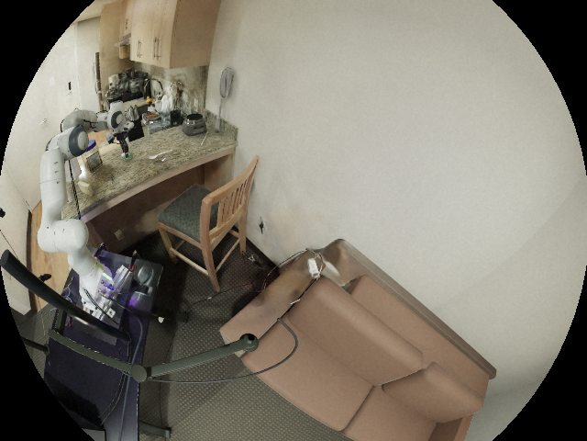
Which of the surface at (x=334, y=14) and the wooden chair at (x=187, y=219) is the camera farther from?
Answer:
wooden chair at (x=187, y=219)
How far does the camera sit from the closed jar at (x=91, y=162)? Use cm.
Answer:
73.0
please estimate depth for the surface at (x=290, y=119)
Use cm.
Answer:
96.4
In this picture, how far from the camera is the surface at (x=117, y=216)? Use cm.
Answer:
122.3
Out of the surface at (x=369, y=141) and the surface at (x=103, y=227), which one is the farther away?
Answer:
surface at (x=103, y=227)
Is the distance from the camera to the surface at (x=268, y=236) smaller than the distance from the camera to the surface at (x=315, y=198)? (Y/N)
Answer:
N
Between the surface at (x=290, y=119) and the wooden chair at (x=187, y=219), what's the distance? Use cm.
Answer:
85.4
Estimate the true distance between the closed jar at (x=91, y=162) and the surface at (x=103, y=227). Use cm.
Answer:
66.7
